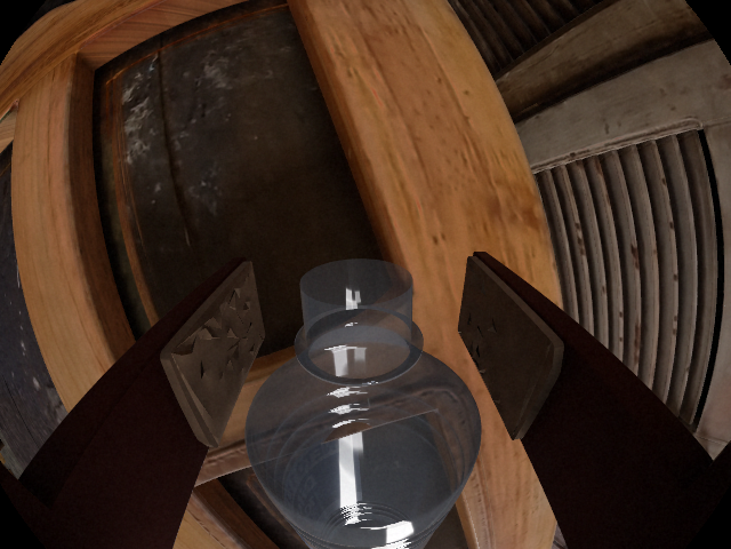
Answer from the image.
So which is further, the clear bottle seen at x=391, y=413 or pixel x=142, y=285?
pixel x=142, y=285
So which is further, pixel x=642, y=137 or pixel x=145, y=177?
pixel x=642, y=137
Tell me the distance from the camera to pixel x=144, y=238. Give it in centimetres. No need to be exact. Leave out the unit.
16
what is distance of pixel x=206, y=237 to the camera
Give it in centimetres. No need to be exact. Leave out the unit.
16
In this picture, how far from the camera is pixel x=547, y=288? Give it in centimetres. No need to be exact. Leave out the unit.
16
Estimate the camera's range to pixel x=495, y=466. Give it in centimetres. No need to be exact. Leave out the unit.
16
